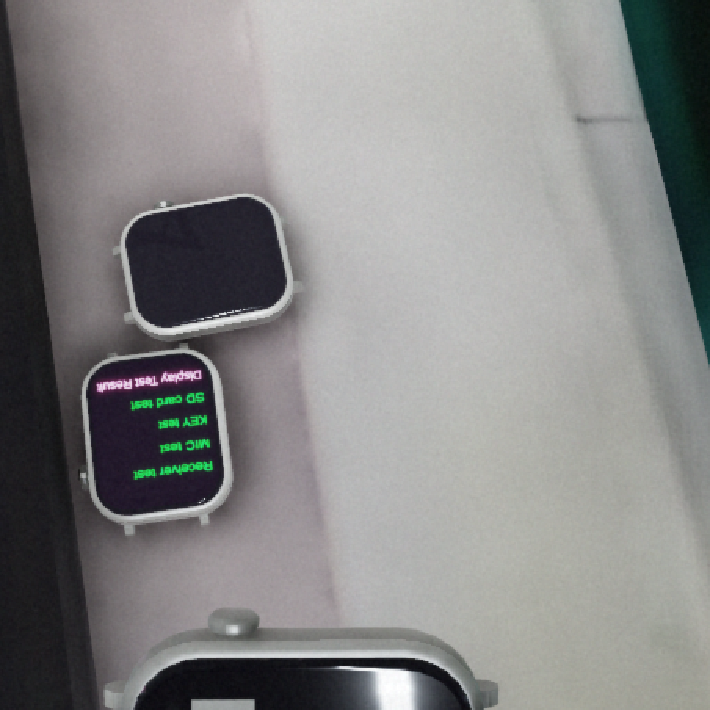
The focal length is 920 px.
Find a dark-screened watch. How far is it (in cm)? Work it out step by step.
Location: (206, 284)
Edges: (125, 278), (286, 249)
Span in the image = sqrt((286 - 125)^2 + (278 - 249)^2) = 164 px
Real span: about 4.4 cm
Distance = focal length * real span / span in the image = 920 * 4.4 / 164 = 24.7 cm
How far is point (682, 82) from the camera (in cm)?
29.6
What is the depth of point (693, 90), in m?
0.295
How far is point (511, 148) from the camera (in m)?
0.273
